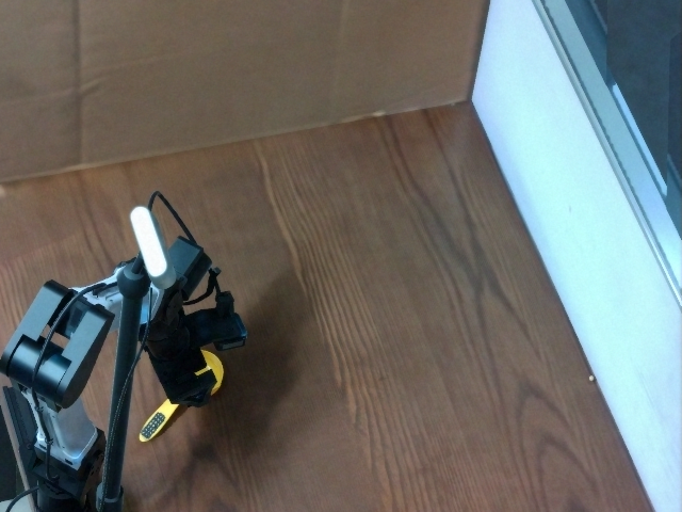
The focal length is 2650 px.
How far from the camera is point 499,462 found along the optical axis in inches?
141.65

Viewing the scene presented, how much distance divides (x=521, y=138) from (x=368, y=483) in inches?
22.56

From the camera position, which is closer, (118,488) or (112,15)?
(118,488)

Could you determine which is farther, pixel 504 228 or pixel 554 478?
pixel 504 228

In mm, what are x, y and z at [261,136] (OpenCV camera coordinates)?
(-117, -176, 3896)

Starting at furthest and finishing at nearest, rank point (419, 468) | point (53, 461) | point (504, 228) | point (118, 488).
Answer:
point (504, 228) → point (419, 468) → point (53, 461) → point (118, 488)

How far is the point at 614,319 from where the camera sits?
3577mm

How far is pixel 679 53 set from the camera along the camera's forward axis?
128.70 inches

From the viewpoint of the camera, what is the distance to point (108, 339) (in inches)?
144.14

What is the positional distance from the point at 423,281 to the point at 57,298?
779 mm

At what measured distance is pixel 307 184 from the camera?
3.854 m

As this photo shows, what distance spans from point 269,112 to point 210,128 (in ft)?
0.291

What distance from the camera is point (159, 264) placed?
8.591 ft

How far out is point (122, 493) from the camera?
2.982 m

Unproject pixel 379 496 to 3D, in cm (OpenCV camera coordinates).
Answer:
(5.2, 32.2, 354.9)

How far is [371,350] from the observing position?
3689 mm

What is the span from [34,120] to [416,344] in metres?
0.620
